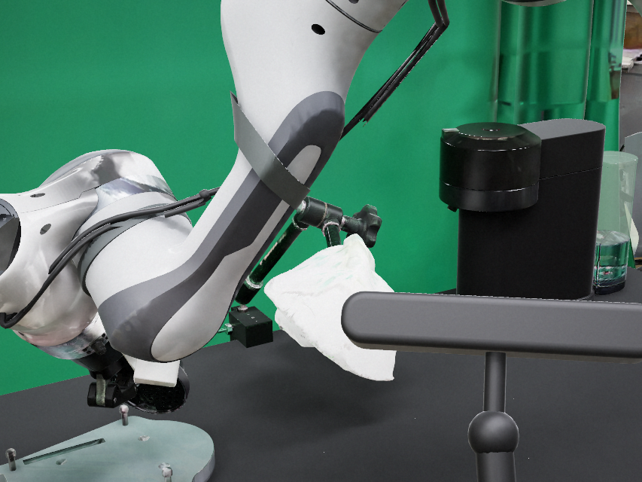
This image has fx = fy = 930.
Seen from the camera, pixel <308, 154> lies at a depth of 0.65 m.
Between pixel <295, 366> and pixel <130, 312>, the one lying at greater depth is pixel <295, 366>.
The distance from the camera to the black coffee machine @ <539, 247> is 1.43 m.
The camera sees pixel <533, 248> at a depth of 1.43 m.
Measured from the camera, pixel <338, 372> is 1.32 m away.
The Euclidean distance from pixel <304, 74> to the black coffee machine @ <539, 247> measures 0.88 m.
